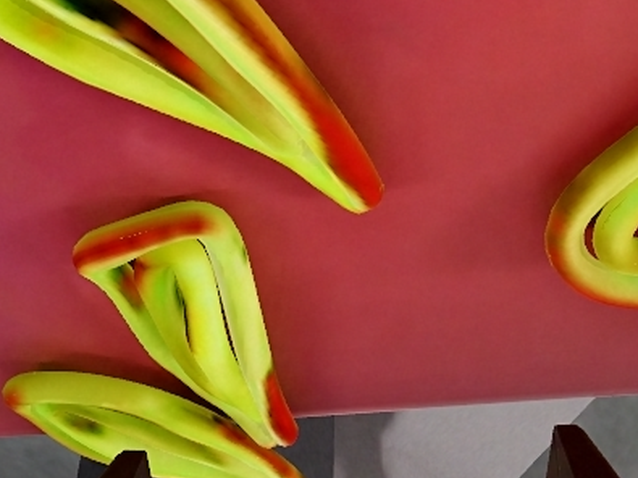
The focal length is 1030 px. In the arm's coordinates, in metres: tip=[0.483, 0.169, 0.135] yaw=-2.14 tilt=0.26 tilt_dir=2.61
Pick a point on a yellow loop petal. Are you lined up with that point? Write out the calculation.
Yellow loop petal: at (163, 333)
Going straight down, the gripper lands at: (351, 208)
Offset right in the picture ≈ -0.033 m
Offset up in the picture ≈ -0.030 m
Picture right, in the arm's axes = (cos(yaw), sin(yaw)) = (cos(-2.14), sin(-2.14)) = (-0.539, -0.842)
Picture up, in the arm's axes = (-sin(yaw), cos(yaw)) = (0.842, -0.539)
Move = offset right × picture right + offset up × picture up = -0.033 × (-0.539, -0.842) + (-0.030) × (0.842, -0.539) = (-0.007, 0.044) m
Target = tip + move = (0.483, 0.169) + (-0.007, 0.044) = (0.476, 0.213) m
Distance to move = √((-0.007)² + 0.044²) = 0.045 m
Lined up (within 0.02 m)? 0.045 ≥ 0.02, so no
